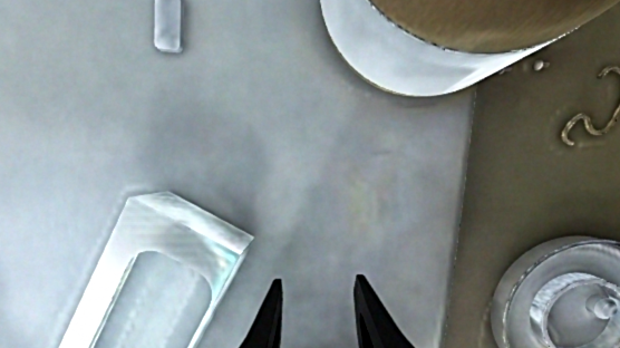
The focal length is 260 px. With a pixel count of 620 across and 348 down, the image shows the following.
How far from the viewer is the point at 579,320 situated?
21.0 cm

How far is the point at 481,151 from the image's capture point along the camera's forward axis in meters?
0.213

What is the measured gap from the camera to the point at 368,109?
209 millimetres

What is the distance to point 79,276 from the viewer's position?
0.694ft

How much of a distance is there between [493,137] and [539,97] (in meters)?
0.045

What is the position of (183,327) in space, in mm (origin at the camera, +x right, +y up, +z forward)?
(-111, -134, 212)

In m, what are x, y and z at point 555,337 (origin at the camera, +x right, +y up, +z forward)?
(0.208, -0.140, 0.211)

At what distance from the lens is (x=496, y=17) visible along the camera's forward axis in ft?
0.324

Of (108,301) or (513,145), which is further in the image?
(513,145)

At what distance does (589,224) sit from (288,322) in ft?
0.860

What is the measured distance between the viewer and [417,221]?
20.9 cm

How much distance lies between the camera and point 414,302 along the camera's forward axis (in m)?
0.210

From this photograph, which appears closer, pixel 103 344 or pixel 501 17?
pixel 501 17

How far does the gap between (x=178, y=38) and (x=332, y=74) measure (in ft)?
0.386

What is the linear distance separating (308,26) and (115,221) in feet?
0.722

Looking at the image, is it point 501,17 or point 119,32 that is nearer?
point 501,17

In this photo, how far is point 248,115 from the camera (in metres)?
0.209
